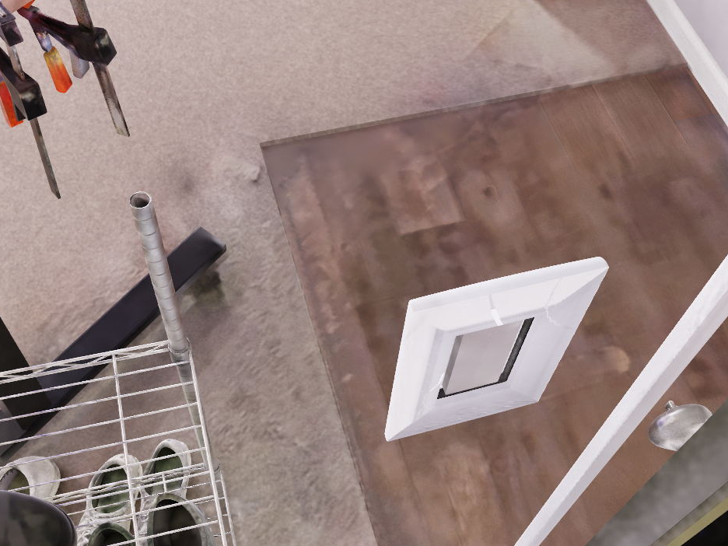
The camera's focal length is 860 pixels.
<question>Which is closer: the wire shoe rack at (174, 335), the light switch at (514, 322)?</question>
<answer>The light switch.</answer>
<question>Which is closer: point (82, 437), point (726, 151)?</question>
<answer>Point (82, 437).</answer>
<question>Which is closer: point (450, 42), point (644, 543)?</question>
<answer>Point (644, 543).</answer>
<question>Straight-line distance, the light switch at (514, 322) to the wire shoe rack at (174, 335)? In cm, please. No need to be exact.</question>
<answer>Approximately 78 cm.</answer>
<question>Now find how far point (644, 543) is from point (1, 127). In cm, please. No need to be exact.</question>
<answer>Approximately 185 cm.</answer>
<question>please estimate depth for point (400, 11)
In cm, please. No need to be exact.</question>
<answer>Approximately 232 cm.</answer>
